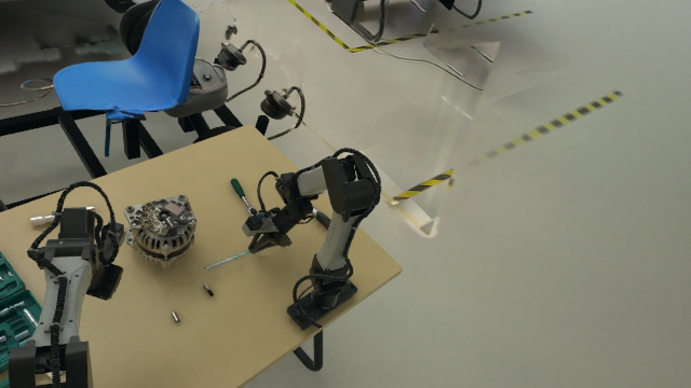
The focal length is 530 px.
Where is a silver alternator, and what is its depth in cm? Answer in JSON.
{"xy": [151, 235], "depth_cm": 127.0}
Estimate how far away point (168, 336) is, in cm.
124.1
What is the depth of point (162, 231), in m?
1.255
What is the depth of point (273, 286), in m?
1.408
